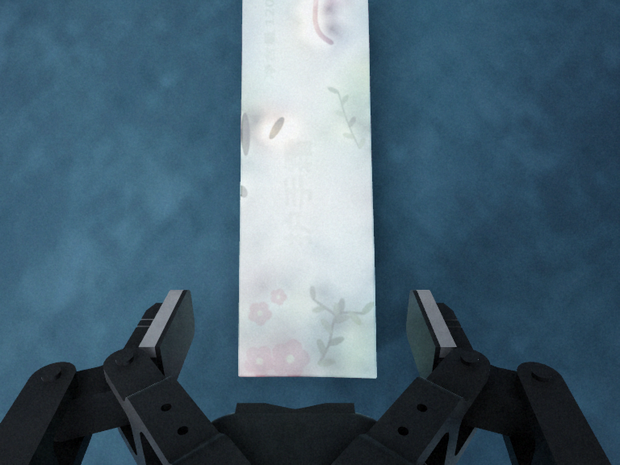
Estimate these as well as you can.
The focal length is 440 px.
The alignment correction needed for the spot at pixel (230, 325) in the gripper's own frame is 3.8 cm left and 4.0 cm down.
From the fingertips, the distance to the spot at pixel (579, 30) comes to 22.1 cm.
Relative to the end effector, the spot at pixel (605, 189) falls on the right.
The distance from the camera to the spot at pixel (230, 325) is 23.1 cm.
